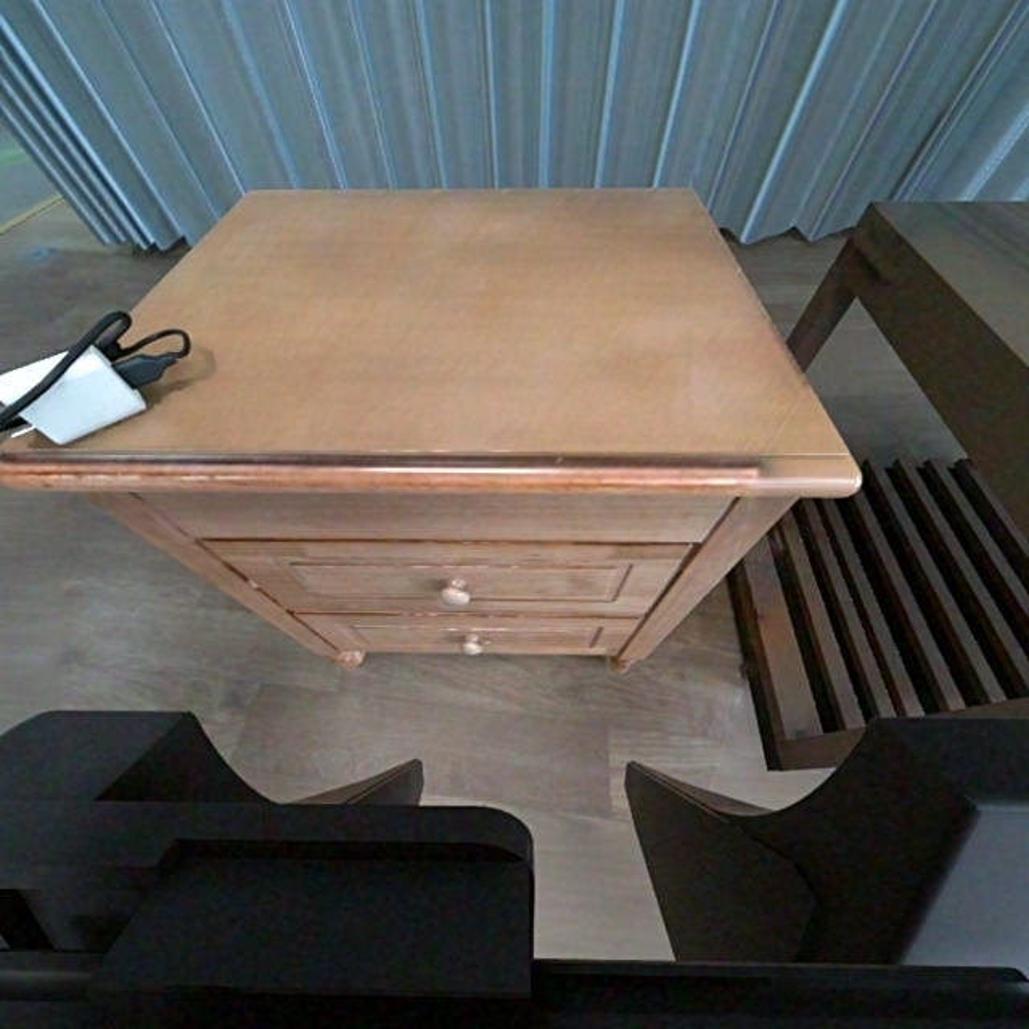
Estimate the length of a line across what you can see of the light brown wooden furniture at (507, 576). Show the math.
Physical span ≈ 38.4 cm
Endpoints: (244, 574), (668, 578)
Span in the image = √((668 − 244)² + (578 − 574)²) = 424 px
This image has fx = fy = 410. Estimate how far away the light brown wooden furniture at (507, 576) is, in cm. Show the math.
Depth = focal length × physical span / span in the image = 410 × 38.4 / 424 = 37.1 cm
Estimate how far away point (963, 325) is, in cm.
36.9
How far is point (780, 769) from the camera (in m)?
0.584
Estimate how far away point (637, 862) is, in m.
0.535
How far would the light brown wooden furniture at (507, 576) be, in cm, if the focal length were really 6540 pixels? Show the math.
Depth = focal length × physical span / span in the image = 6540 × 38.4 / 424 = 592.3 cm
